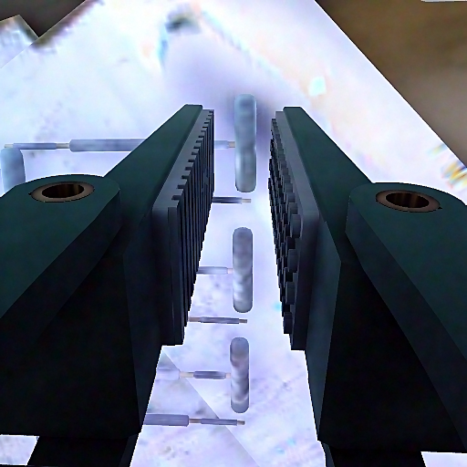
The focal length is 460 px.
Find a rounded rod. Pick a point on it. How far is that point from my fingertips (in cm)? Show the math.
Where the fingertips would meet: pixel (241, 153), depth ≈ 11.9 cm
Rounded rod: pixel (243, 123), depth ≈ 13.7 cm
Ahead = object depth − fingertip depth = 13.7 − 11.9 = 1.8 cm
Right of the fingertips ≈ 0.1 cm
Down from the fingertips ≈ -1.2 cm
Distance = √(ahead² + right² + down²) = √(1.8² + 0.1² + (-1.2)²) = 2.2 cm
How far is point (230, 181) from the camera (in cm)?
15.0
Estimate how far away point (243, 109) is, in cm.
13.6
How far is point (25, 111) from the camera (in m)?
0.145
